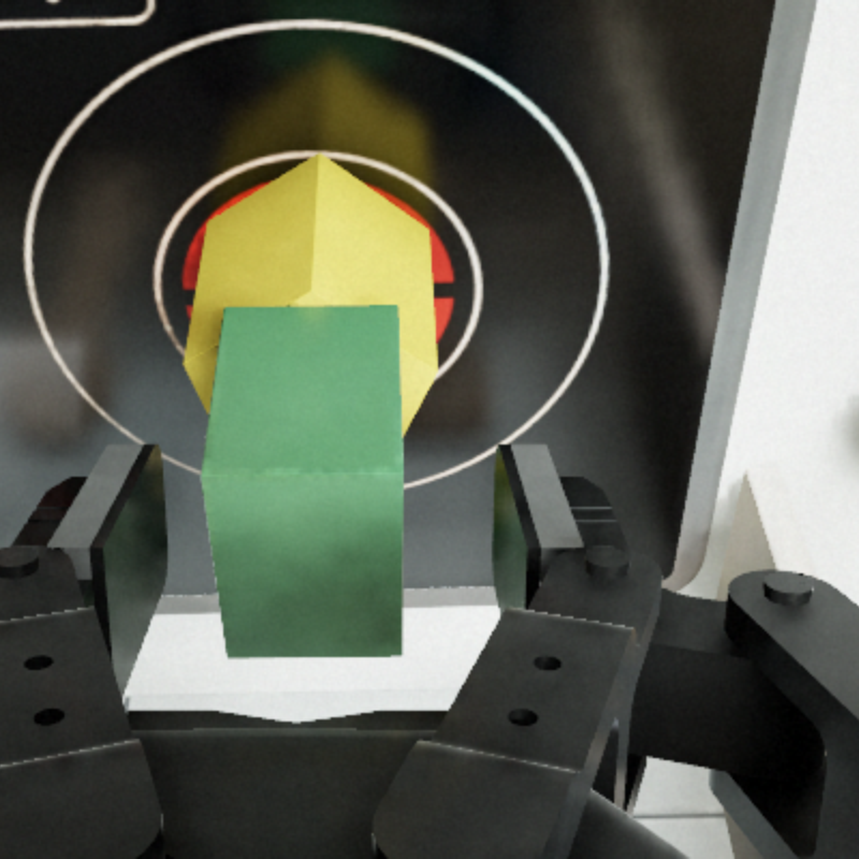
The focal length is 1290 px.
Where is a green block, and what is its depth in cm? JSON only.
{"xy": [282, 458], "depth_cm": 16.9}
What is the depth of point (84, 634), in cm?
11.8
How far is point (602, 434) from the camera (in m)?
0.27
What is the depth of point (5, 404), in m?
0.26
